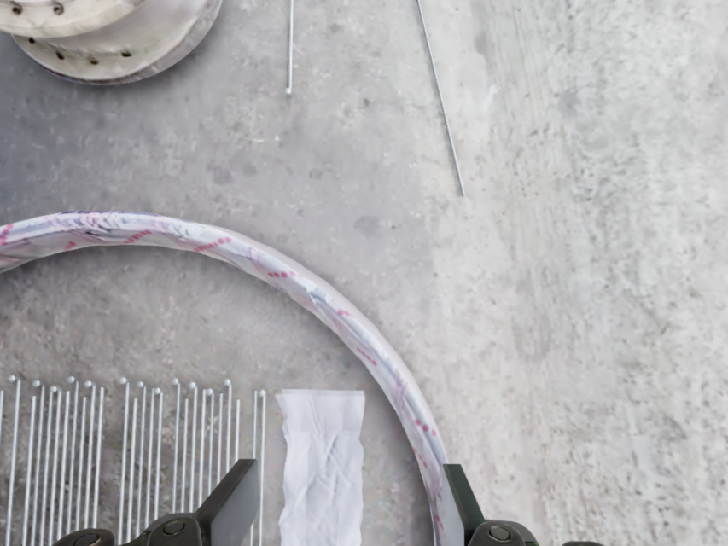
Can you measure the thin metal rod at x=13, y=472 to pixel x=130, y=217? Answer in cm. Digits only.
21.0
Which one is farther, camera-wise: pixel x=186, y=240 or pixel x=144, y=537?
pixel x=186, y=240
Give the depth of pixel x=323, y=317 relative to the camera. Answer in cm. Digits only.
24.5
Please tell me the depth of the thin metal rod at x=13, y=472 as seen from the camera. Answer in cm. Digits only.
27.6
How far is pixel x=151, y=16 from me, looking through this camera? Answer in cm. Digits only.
25.4
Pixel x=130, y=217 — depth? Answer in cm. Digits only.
23.8
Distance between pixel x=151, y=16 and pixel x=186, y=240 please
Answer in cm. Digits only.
15.1
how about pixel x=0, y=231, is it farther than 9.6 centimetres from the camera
yes
